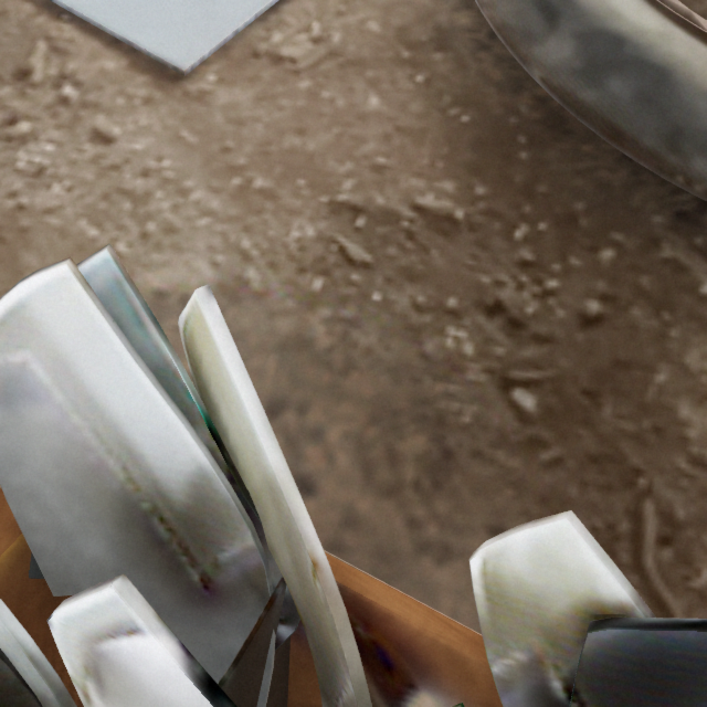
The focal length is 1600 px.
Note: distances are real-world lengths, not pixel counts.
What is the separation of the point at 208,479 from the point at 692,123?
28.1 centimetres

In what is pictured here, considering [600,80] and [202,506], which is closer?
[202,506]

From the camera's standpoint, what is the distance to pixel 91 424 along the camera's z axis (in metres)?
0.340

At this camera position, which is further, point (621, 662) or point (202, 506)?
point (202, 506)

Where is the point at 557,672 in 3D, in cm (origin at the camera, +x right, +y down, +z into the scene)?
(4.1, 6.4, 32.0)

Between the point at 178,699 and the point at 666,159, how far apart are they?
34.3cm

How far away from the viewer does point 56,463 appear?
0.346 metres

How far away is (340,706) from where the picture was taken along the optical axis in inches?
13.82

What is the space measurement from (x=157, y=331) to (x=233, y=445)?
0.033 meters

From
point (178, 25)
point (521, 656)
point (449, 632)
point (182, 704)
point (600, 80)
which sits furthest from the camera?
point (178, 25)

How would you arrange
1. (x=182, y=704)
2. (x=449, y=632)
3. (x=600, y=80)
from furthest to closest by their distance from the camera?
(x=600, y=80), (x=449, y=632), (x=182, y=704)

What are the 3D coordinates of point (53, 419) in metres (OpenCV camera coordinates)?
(-0.064, 0.014, 0.340)

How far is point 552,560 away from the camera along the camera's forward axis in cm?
30.1

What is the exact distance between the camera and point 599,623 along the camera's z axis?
0.301 m

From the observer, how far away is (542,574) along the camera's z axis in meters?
0.304

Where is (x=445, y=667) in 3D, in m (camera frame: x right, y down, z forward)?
(0.020, 0.069, 0.351)

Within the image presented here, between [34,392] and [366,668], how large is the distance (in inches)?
3.96

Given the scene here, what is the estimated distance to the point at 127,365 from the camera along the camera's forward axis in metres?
0.331

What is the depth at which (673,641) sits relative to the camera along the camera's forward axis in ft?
0.968

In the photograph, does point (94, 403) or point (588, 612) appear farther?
point (94, 403)

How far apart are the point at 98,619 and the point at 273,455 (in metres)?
0.057

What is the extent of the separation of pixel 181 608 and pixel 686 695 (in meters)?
0.119

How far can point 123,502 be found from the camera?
1.146 feet
